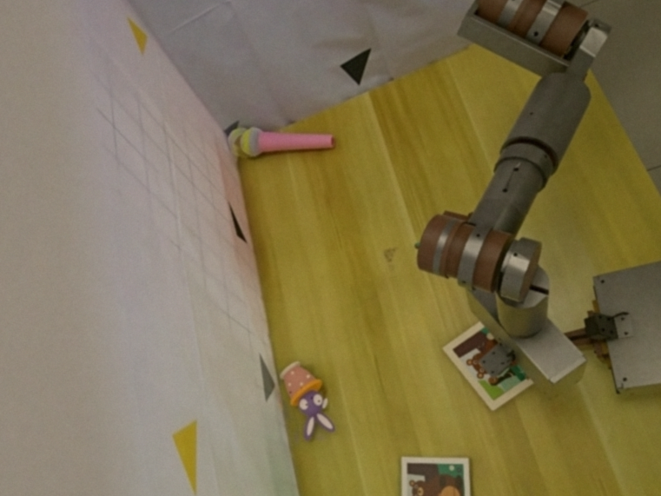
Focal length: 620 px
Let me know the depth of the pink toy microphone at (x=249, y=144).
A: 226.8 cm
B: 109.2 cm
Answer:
B
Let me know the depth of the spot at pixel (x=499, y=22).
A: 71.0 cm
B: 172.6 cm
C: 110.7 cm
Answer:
A
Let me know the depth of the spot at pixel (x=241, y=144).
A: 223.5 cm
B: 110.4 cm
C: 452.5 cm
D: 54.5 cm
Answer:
B
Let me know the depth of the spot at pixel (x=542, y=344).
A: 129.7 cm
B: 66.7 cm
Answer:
B
